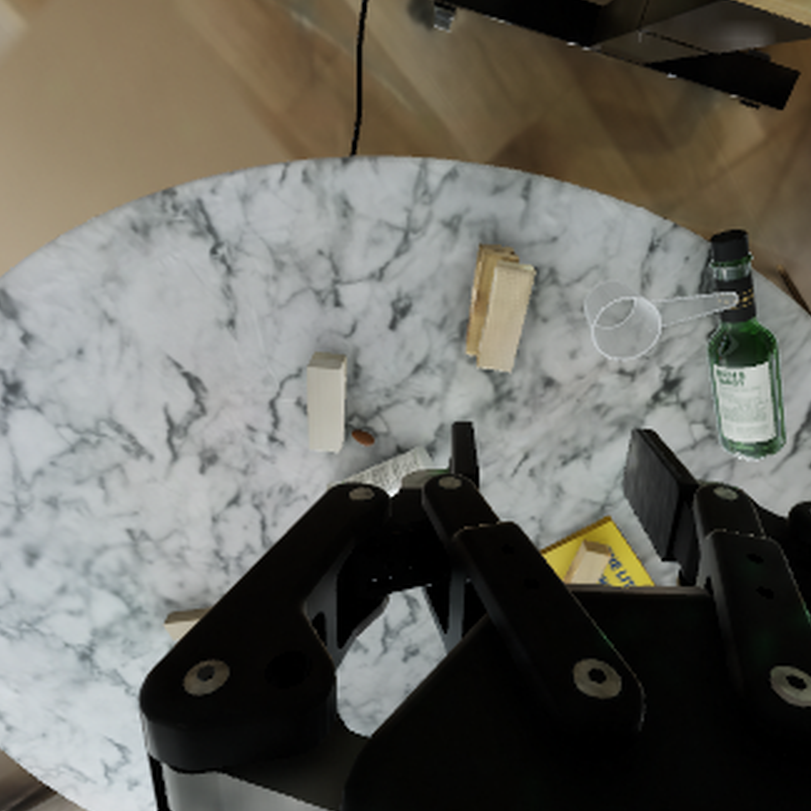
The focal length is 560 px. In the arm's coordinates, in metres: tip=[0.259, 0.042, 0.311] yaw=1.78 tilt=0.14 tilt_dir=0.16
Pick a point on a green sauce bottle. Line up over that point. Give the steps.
Green sauce bottle: at (742, 407)
Going straight down, the gripper lands at: (498, 244)
Offset right in the picture ~ 0.186 m
Offset up in the picture ~ -0.099 m
Picture right, in the arm's axes = (cos(yaw), sin(yaw)) = (cos(1.78), sin(1.78)) = (-0.208, 0.978)
Picture up, in the arm's axes = (-sin(yaw), cos(yaw)) = (-0.978, -0.208)
Move = offset right * picture right + offset up * picture up = 0.186 * (-0.208, 0.978) + (-0.099) * (-0.978, -0.208) = (0.058, 0.202) m
New position = tip + move = (0.259, 0.042) + (0.058, 0.202) = (0.317, 0.244) m
Length of the move = sqrt(0.058**2 + 0.202**2) = 0.210 m
Lined up already (within 0.02 m)? 0.210 >= 0.02, so no
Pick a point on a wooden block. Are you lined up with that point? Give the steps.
Wooden block: at (495, 335)
Going straight down, the gripper lands at: (498, 244)
Offset right in the picture ~ 0.000 m
Offset up in the picture ~ -0.052 m
Picture right, in the arm's axes = (cos(yaw), sin(yaw)) = (cos(1.78), sin(1.78)) = (-0.208, 0.978)
Picture up, in the arm's axes = (-sin(yaw), cos(yaw)) = (-0.978, -0.208)
Move = offset right * picture right + offset up * picture up = 0.000 * (-0.208, 0.978) + (-0.052) * (-0.978, -0.208) = (0.051, 0.011) m
New position = tip + move = (0.259, 0.042) + (0.051, 0.011) = (0.310, 0.053) m
Length of the move = sqrt(0.051**2 + 0.011**2) = 0.052 m
Lined up (within 0.02 m)? 0.052 >= 0.02, so no
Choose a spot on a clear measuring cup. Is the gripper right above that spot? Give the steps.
Clear measuring cup: at (615, 325)
Going straight down, the gripper lands at: (498, 244)
Offset right in the picture ~ 0.094 m
Offset up in the picture ~ -0.057 m
Picture right, in the arm's axes = (cos(yaw), sin(yaw)) = (cos(1.78), sin(1.78)) = (-0.208, 0.978)
Picture up, in the arm's axes = (-sin(yaw), cos(yaw)) = (-0.978, -0.208)
Move = offset right * picture right + offset up * picture up = 0.094 * (-0.208, 0.978) + (-0.057) * (-0.978, -0.208) = (0.036, 0.104) m
New position = tip + move = (0.259, 0.042) + (0.036, 0.104) = (0.295, 0.146) m
Length of the move = sqrt(0.036**2 + 0.104**2) = 0.110 m
Lined up (within 0.02 m)? 0.110 >= 0.02, so no
